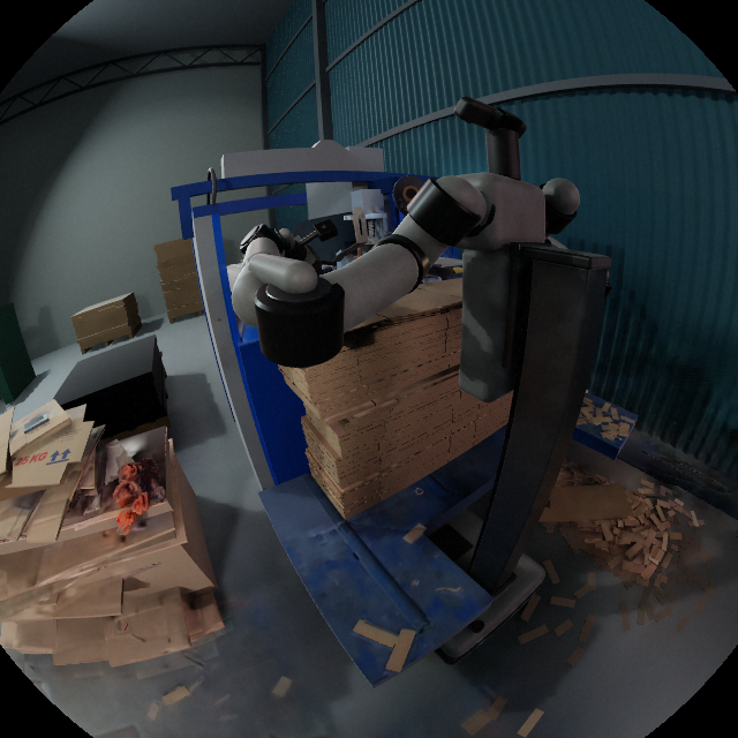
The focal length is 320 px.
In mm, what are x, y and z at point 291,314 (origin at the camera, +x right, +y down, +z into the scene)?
(-65, -46, 259)

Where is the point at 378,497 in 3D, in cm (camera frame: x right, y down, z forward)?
(3.4, 44.6, 104.0)

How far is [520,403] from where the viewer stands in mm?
527

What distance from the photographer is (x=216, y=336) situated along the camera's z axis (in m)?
0.881

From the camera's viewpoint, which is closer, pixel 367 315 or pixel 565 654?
pixel 367 315

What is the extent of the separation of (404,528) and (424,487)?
20.8cm

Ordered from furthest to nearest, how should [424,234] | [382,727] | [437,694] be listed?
[437,694]
[382,727]
[424,234]

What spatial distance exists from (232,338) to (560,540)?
159.0 cm

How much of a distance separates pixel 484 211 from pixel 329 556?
98.7 cm

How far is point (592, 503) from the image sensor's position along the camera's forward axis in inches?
48.91

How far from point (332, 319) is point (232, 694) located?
1.305 metres

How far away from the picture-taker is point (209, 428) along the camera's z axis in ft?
7.094

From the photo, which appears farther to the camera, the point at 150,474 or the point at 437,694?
the point at 150,474

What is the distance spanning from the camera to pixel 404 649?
570mm

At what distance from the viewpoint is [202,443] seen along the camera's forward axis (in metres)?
1.995

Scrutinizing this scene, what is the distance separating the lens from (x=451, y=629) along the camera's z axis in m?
0.617

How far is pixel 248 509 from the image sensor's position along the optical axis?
1.473 metres
